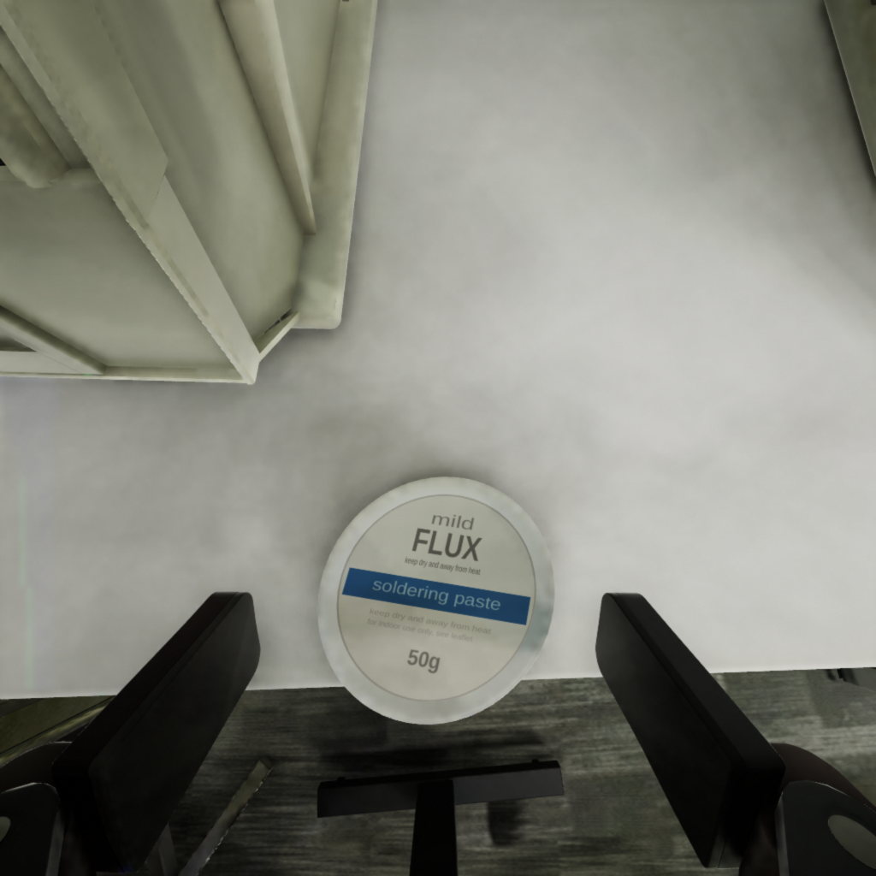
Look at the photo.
The horizontal and vertical correction to target the spot at (455, 21) is 11 millimeters right and 228 millimeters up.
Only counting the approach direction, the spot at (455, 21) is forward of the fingertip plane by 151 millimeters.
For the fingers to line up with the spot at (672, 297), the hand should shift 97 millimeters right.
The gap between the jaw tips and the spot at (195, 35) is about 138 millimeters.
In the gripper frame, the vertical correction needed to align with the spot at (672, 297) is 82 millimeters up.
